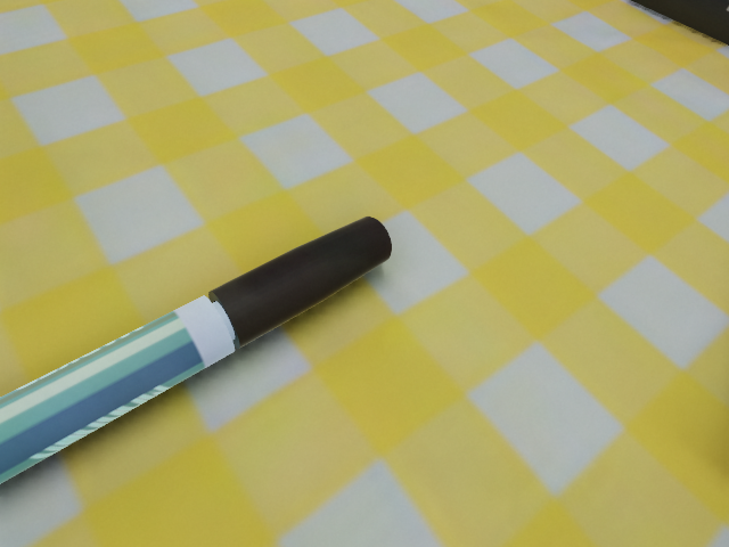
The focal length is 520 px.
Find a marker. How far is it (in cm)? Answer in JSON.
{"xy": [158, 367], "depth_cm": 10.8}
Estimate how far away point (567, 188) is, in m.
0.175
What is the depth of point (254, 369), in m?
0.125
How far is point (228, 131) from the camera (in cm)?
17.5
